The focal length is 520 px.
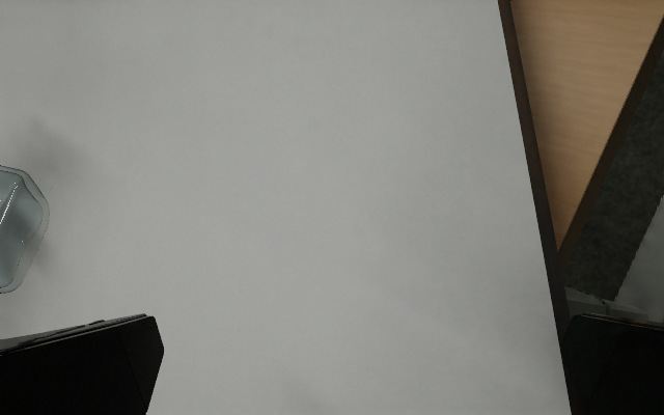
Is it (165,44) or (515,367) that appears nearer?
(515,367)

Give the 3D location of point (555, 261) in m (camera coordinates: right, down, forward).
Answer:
(0.072, 0.017, 0.166)

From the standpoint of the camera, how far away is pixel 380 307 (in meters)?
0.184

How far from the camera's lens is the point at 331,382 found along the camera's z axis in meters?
0.191

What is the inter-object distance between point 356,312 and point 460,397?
47 millimetres

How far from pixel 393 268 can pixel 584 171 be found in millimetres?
71

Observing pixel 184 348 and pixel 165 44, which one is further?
pixel 165 44

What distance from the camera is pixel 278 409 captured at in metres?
0.203

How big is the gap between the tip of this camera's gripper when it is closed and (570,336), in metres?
0.045

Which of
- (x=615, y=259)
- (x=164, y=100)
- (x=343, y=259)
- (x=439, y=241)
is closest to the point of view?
(x=439, y=241)

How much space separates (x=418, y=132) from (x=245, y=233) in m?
0.092

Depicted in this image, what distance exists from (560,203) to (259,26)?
0.164m

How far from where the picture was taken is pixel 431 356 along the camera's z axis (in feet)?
0.556

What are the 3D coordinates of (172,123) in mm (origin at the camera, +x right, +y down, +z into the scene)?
(-87, -46, 283)

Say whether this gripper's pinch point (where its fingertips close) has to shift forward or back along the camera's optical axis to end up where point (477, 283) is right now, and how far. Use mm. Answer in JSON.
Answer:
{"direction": "forward", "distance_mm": 58}

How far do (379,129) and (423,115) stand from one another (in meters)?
0.019

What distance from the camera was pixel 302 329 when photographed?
0.203 meters

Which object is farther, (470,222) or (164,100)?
(164,100)

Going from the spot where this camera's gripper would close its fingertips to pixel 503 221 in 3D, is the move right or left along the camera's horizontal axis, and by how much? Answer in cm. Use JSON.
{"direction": "right", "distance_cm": 4.8}

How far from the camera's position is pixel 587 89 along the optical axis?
0.576 feet

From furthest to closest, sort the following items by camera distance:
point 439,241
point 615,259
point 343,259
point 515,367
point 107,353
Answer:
point 615,259
point 343,259
point 439,241
point 515,367
point 107,353

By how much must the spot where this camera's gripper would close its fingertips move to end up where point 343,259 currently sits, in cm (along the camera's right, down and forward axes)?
(-0.2, -0.1, 9.1)

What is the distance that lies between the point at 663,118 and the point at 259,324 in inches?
29.13

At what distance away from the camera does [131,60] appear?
32.2 cm

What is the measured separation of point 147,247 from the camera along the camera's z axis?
275mm

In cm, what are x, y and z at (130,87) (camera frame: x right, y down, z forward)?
(-12.3, -7.3, 31.6)

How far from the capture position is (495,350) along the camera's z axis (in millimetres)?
158
